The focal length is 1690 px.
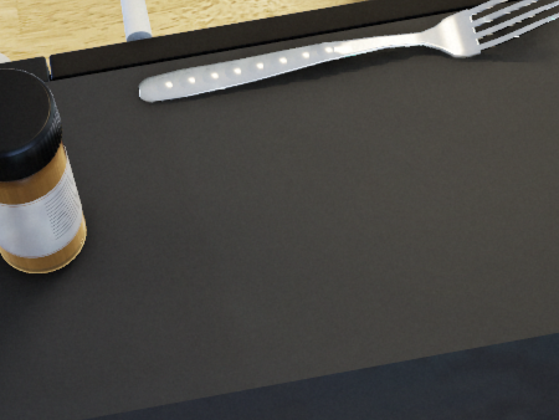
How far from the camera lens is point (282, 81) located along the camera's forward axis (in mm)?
826

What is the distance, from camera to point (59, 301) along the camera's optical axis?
77.0 centimetres

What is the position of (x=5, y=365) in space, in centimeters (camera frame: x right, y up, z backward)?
(-12.2, -6.9, -75.4)

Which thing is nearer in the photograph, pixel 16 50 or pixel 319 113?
pixel 319 113

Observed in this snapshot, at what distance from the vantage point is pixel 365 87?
0.82 m

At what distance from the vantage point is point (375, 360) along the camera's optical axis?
2.454 ft

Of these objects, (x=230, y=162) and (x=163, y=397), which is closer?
(x=163, y=397)

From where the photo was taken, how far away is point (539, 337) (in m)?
0.75

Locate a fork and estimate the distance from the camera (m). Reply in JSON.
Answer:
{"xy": [454, 44], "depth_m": 0.829}

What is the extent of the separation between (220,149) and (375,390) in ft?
0.45

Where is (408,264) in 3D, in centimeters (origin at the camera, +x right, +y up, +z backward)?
(5.9, -2.5, -77.2)

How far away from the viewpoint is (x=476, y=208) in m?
0.79

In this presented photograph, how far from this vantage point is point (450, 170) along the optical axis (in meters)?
0.80

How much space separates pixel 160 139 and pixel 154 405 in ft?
0.45

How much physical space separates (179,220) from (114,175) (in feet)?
0.13

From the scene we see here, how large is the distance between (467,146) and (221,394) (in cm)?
17.0

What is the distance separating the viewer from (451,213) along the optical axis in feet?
2.57
